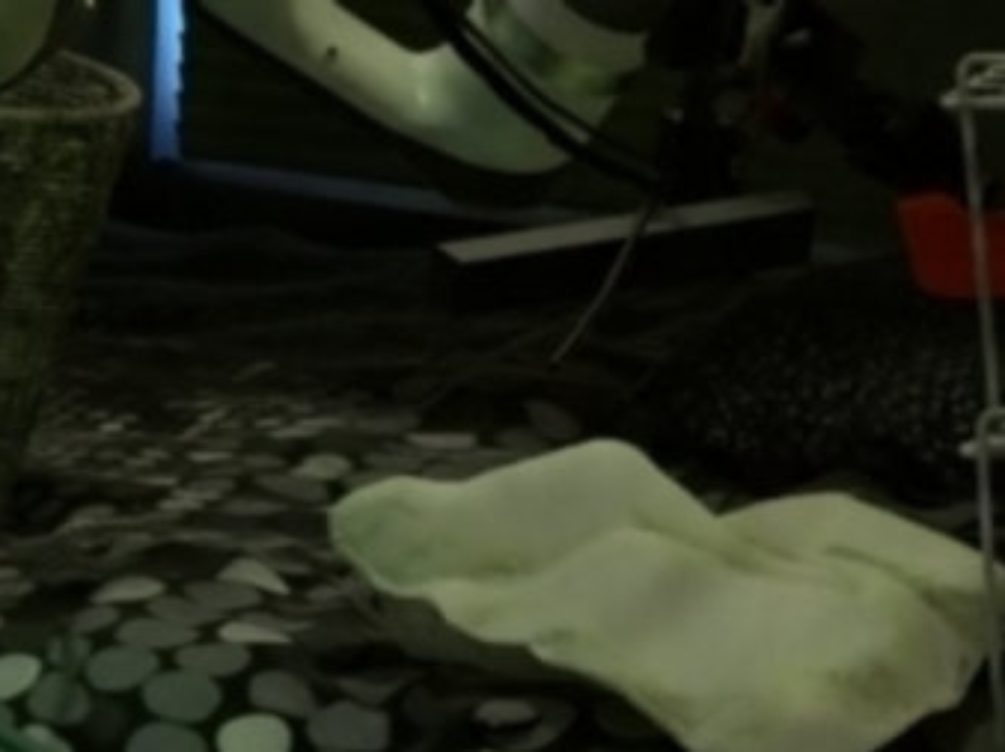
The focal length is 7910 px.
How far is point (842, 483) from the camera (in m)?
4.700
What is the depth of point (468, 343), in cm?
521.7
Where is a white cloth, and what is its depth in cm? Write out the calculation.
Location: (685, 607)
Endpoints: (377, 482), (962, 698)
Apparent size = √((962 - 377)² + (698 - 482)²) = 624 px
Physical size ≈ 33.8 cm
Distance from the camera = focal length · physical size / apparent size = 7910 · 33.8 / 624 = 428.5 cm
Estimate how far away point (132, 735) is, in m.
4.197
